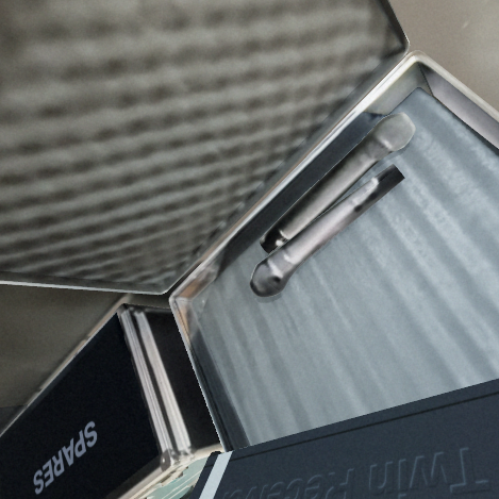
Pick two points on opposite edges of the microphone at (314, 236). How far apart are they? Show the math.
True size ~ 26.1 cm
Endpoints: (253, 292), (393, 164)
Apparent size = sqrt((393 - 253)**2 + (292 - 164)**2) = 190 px
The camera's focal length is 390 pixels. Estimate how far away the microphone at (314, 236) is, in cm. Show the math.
Distance = focal length * true size / apparent size = 390 * 26.1 / 190 = 53.6 cm
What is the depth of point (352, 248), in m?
0.539
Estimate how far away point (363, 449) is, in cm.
33.3
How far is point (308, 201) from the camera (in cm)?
55.4
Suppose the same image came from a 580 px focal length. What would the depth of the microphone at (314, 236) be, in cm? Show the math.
Distance = focal length * true size / apparent size = 580 * 26.1 / 190 = 79.7 cm
